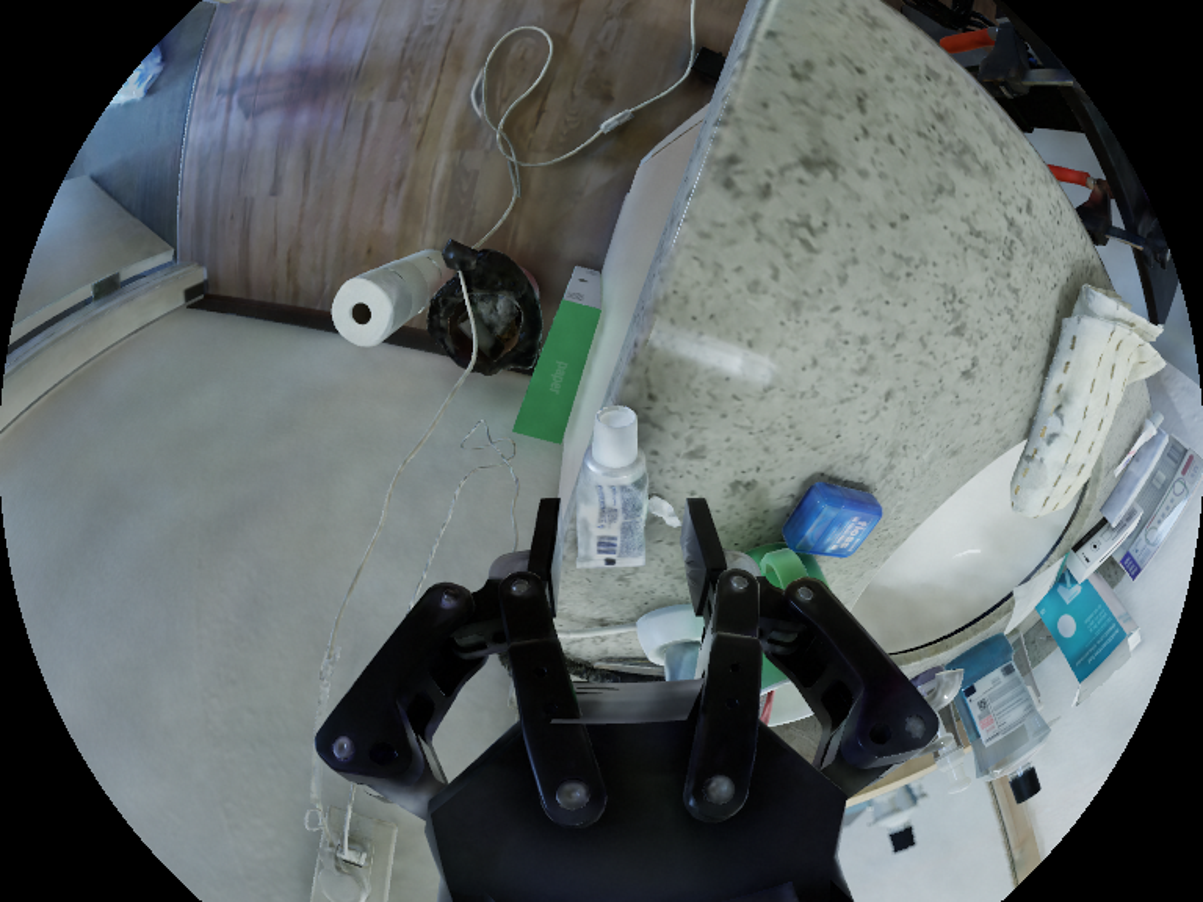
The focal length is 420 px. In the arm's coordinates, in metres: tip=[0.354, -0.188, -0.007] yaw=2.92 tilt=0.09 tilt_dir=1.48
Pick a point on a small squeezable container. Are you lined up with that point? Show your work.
Small squeezable container: at (600, 505)
Where the gripper would land: (620, 485)
Offset right in the image ≈ -0.007 m
Offset up in the image ≈ -0.018 m
Image right, in the arm's axes = (cos(yaw), sin(yaw)) = (cos(2.92), sin(2.92)) = (-0.976, 0.220)
Image up, in the arm's axes = (-sin(yaw), cos(yaw)) = (-0.220, -0.976)
Move = offset right × image right + offset up × image up = -0.007 × (-0.976, 0.220) + (-0.018) × (-0.220, -0.976) = (0.011, 0.016) m
New position = tip + move = (0.354, -0.188) + (0.011, 0.016) = (0.365, -0.172) m
Distance to move = √(0.011² + 0.016²) = 0.019 m
Lined up (within 0.02 m)? 0.019 < 0.02, so yes
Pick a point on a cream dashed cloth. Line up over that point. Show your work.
Cream dashed cloth: at (1051, 487)
Where the gripper would land: (620, 485)
Offset right in the image ≈ 0.298 m
Offset up in the image ≈ -0.009 m
Image right, in the arm's axes = (cos(yaw), sin(yaw)) = (cos(2.92), sin(2.92)) = (-0.976, 0.220)
Image up, in the arm's axes = (-sin(yaw), cos(yaw)) = (-0.220, -0.976)
Move = offset right × image right + offset up × image up = 0.298 × (-0.976, 0.220) + (-0.009) × (-0.220, -0.976) = (-0.289, 0.074) m
New position = tip + move = (0.354, -0.188) + (-0.289, 0.074) = (0.065, -0.114) m
Distance to move = √((-0.289)² + 0.074²) = 0.298 m
Lined up already (within 0.02 m)? 0.298 ≥ 0.02, so no
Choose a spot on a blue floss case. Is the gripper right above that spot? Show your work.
Blue floss case: at (854, 517)
Where the gripper would land: (620, 485)
Offset right in the image ≈ 0.125 m
Offset up in the image ≈ -0.031 m
Image right, in the arm's axes = (cos(yaw), sin(yaw)) = (cos(2.92), sin(2.92)) = (-0.976, 0.220)
Image up, in the arm's axes = (-sin(yaw), cos(yaw)) = (-0.220, -0.976)
Move = offset right × image right + offset up × image up = 0.125 × (-0.976, 0.220) + (-0.031) × (-0.220, -0.976) = (-0.115, 0.058) m
New position = tip + move = (0.354, -0.188) + (-0.115, 0.058) = (0.239, -0.130) m
Distance to move = √((-0.115)² + 0.058²) = 0.129 m
Lined up (within 0.02 m)? 0.129 ≥ 0.02, so no
